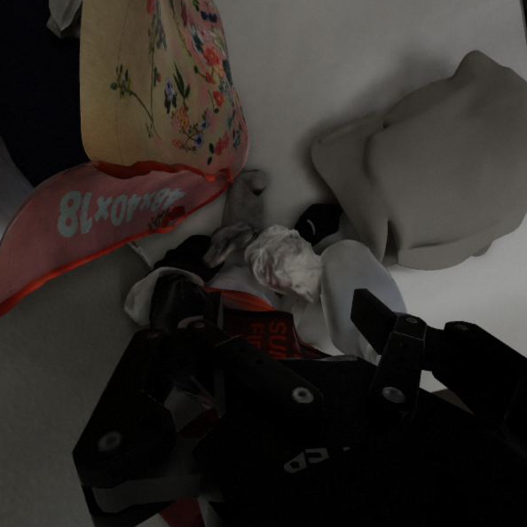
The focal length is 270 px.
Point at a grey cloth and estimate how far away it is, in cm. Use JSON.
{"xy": [482, 126], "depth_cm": 36.5}
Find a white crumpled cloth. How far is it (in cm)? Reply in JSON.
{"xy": [301, 271], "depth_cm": 39.8}
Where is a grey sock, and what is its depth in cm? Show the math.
Location: (246, 188)
Edge pixels: (226, 195), (263, 201)
Apparent size = sqrt((263 - 226)**2 + (201 - 195)**2) = 37 px
Actual size ~ 7.4 cm
Distance = focal length * actual size / apparent size = 270 * 7.4 / 37 = 54.0 cm
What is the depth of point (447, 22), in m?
0.40
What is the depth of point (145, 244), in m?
0.59
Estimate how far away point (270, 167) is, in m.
0.51
